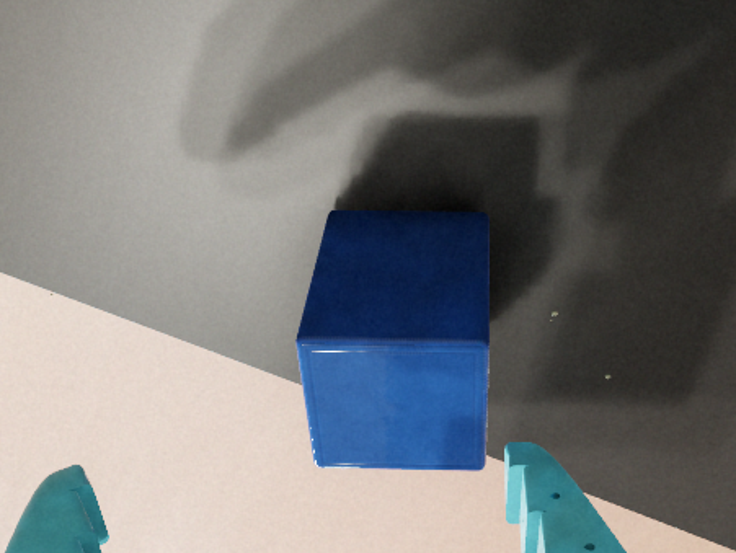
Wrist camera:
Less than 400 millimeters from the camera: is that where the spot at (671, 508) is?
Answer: Yes
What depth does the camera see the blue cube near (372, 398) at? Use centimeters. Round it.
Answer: Around 14 centimeters.
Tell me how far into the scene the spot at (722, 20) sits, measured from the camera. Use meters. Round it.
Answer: Roughly 0.14 meters from the viewpoint.
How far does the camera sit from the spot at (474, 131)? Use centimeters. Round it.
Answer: It's 15 centimeters away.
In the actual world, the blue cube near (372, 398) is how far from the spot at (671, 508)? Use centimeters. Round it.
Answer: Straight line: 10 centimeters.
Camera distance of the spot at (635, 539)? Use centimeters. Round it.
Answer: Looks like 21 centimeters.
